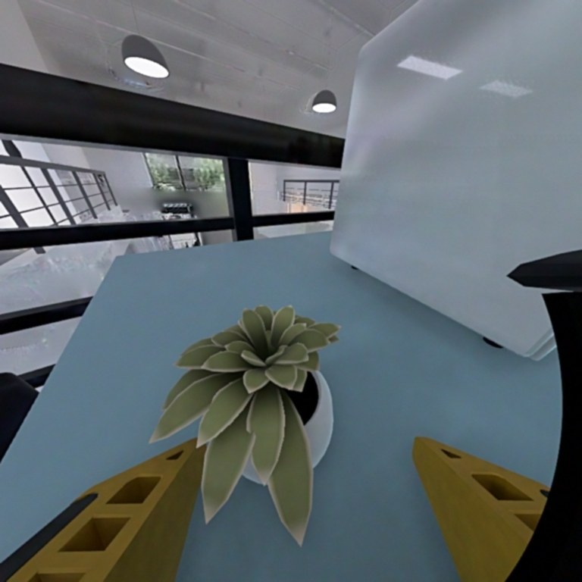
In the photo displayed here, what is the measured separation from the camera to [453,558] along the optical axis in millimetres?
64

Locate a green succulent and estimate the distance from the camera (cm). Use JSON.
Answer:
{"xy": [242, 383], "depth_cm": 7.1}

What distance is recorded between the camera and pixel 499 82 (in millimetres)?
120

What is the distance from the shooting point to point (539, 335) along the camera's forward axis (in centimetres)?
12.5

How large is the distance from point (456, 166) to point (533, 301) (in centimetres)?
11.6

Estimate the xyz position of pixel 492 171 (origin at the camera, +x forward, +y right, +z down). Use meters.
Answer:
(0.131, 0.146, -0.086)

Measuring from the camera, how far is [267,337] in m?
0.092

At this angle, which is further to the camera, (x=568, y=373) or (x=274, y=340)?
(x=274, y=340)

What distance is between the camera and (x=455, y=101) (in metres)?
0.141

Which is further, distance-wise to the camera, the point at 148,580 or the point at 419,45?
the point at 419,45

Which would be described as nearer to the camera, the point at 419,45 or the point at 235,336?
the point at 235,336

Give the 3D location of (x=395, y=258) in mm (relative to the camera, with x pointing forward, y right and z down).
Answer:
(211, 123, -38)

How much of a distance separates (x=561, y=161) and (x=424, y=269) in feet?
0.321

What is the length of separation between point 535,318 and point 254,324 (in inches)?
7.49

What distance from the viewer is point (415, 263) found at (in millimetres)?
191

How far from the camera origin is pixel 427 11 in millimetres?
147

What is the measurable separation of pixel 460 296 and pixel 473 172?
0.100 metres

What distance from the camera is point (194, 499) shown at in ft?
0.243
